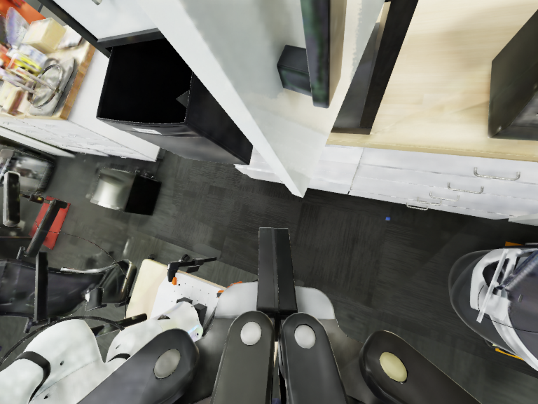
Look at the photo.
With 0.09 m more along my pointing direction, would I still be short of pixel <282, 24>? (yes/no)
No.
From the tips of the fingers, how far forward along the approach axis is pixel <252, 120>?
0.028 m.
sideways move needed to align with pixel <252, 120>?
0.010 m left.
Determine the left-right offset of pixel <235, 67> from the fingertips.
0.014 m left.
In the approach direction, what's the distance between the fingertips and pixel <235, 67>?
0.014 m.
